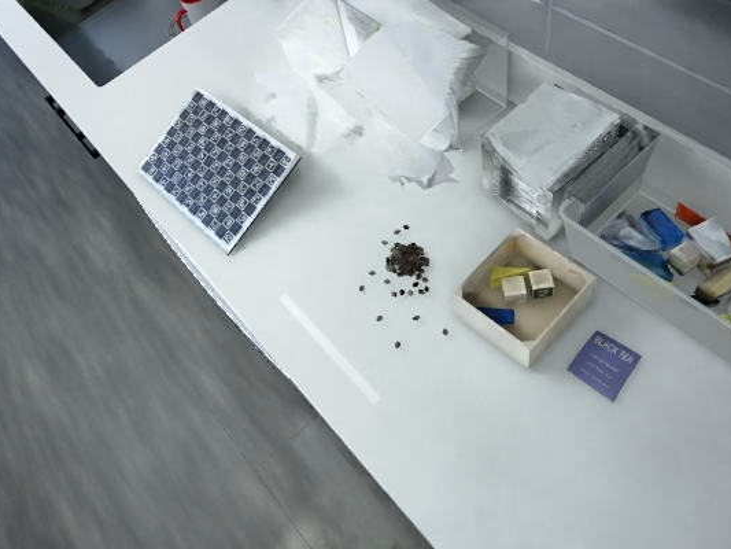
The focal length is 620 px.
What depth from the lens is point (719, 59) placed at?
0.738 meters

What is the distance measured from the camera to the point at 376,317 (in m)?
0.920

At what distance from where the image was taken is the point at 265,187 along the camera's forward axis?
3.381 ft

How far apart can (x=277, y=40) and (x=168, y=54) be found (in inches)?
9.88

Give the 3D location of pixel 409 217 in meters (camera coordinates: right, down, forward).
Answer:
(0.070, -0.092, 1.001)

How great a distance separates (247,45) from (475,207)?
2.118 ft

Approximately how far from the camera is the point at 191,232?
1068 mm

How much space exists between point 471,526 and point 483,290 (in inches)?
12.70

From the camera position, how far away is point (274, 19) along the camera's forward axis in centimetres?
132.6

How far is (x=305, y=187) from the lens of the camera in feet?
3.521

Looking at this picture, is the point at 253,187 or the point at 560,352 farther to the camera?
the point at 253,187

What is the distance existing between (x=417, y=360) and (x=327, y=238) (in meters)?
0.263

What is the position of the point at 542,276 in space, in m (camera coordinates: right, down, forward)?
(0.245, 0.003, 0.867)

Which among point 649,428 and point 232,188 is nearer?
point 649,428

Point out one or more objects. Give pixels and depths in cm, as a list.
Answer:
- checkered rectangular board (214, 153): 109.6 cm
- small box (552, 317): 86.6 cm

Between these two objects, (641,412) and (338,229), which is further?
(338,229)

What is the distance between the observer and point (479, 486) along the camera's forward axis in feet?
2.546

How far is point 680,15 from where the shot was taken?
2.425 feet
